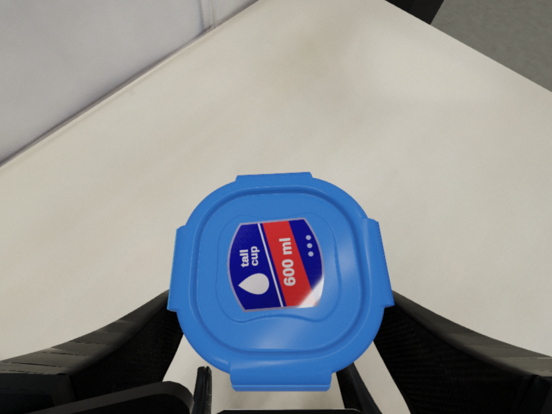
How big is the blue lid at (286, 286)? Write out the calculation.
Actual size ≈ 8.4 cm
Edges: (199, 203), (359, 356)
Apparent size = √((359 - 199)² + (356 - 203)²) = 221 px
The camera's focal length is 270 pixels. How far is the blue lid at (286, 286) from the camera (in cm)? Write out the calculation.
Distance from the camera = focal length × actual size / apparent size = 270 × 8.4 / 221 = 10.3 cm
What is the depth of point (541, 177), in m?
0.335
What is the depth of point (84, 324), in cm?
27.3
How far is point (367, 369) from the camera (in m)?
0.260
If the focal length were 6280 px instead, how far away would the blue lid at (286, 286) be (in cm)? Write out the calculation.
Distance from the camera = focal length × actual size / apparent size = 6280 × 8.4 / 221 = 238.7 cm
